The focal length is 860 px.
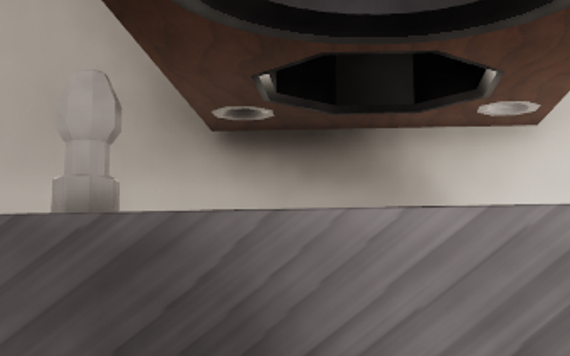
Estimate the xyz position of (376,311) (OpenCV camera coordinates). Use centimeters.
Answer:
(0.8, 1.1, 7.1)

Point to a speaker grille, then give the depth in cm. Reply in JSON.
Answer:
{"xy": [387, 329], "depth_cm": 7.1}

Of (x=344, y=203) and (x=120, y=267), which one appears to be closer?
(x=120, y=267)

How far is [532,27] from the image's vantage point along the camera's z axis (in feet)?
0.46

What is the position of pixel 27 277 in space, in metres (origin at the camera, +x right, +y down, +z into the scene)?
(-0.022, 0.008, 0.074)

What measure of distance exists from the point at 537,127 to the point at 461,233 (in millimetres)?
154

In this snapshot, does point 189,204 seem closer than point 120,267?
No

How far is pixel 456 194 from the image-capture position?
0.708ft

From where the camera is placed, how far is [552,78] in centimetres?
17.1

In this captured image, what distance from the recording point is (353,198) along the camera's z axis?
0.715 ft

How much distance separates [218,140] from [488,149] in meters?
0.07

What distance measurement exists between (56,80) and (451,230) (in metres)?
0.18

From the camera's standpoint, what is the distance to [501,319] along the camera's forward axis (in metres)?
0.07

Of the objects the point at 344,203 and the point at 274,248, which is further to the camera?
the point at 344,203

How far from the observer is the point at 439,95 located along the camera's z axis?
0.19 m

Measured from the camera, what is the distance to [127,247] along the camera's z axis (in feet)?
0.24

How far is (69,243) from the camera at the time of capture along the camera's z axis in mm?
75

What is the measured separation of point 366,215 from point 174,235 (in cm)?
1.6
